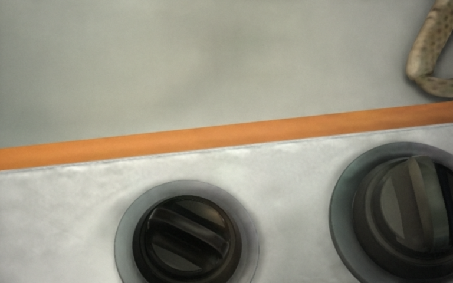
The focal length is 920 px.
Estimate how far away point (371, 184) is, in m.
0.310
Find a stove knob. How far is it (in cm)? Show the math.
Location: (184, 255)
Edges: (132, 238), (241, 238)
Apparent span = 241 - 132 = 109 px
True span: about 3.6 cm
Depth = focal length * true span / apparent span = 920 * 3.6 / 109 = 30.4 cm
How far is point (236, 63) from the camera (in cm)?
101.9
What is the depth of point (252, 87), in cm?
100.7
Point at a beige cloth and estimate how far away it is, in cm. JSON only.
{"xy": [441, 17], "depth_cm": 102.9}
